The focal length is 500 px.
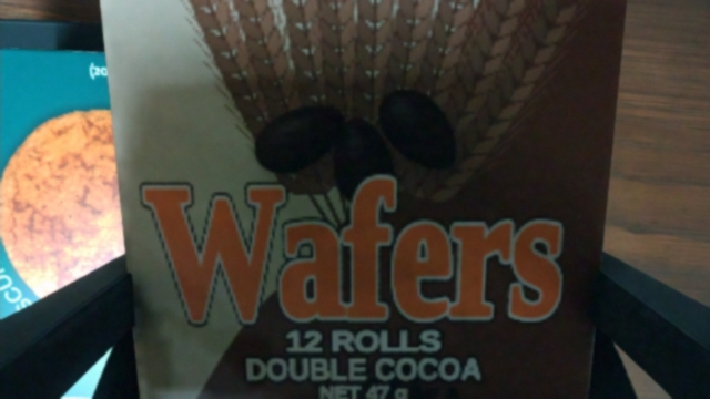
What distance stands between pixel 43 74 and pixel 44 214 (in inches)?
1.35

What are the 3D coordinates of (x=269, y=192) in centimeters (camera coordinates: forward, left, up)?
(7.5, 1.3, 0.1)

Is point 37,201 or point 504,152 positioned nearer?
point 504,152

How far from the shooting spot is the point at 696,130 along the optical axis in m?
0.245

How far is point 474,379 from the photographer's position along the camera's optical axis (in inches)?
3.20

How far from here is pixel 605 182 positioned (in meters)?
0.075

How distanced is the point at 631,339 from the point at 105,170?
0.116m

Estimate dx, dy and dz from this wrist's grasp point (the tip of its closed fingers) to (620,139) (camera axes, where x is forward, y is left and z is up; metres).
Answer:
(0.147, -0.128, 0.041)

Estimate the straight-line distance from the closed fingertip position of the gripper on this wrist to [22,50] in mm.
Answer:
94

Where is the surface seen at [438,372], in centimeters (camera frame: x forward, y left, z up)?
(8.1, -1.3, -2.8)

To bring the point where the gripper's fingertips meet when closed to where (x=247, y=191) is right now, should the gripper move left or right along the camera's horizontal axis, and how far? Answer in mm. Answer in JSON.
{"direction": "left", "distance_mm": 17}

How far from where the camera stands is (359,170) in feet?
0.244

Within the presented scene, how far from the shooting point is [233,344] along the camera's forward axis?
8.0 cm

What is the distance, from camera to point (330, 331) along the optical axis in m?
0.080

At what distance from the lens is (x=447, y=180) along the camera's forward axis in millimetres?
75

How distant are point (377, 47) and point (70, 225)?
9.8cm

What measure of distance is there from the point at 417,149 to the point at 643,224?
0.228 metres

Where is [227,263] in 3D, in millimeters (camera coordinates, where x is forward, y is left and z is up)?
(78, 20, -10)

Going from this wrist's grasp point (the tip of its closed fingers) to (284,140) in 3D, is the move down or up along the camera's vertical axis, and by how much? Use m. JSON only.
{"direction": "up", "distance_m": 0.021}

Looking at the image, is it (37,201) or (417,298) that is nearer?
(417,298)

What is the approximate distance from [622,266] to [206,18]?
0.240 ft

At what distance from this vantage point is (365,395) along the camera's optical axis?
0.268ft

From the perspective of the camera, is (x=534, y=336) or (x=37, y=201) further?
(x=37, y=201)

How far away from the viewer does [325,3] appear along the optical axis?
0.070m
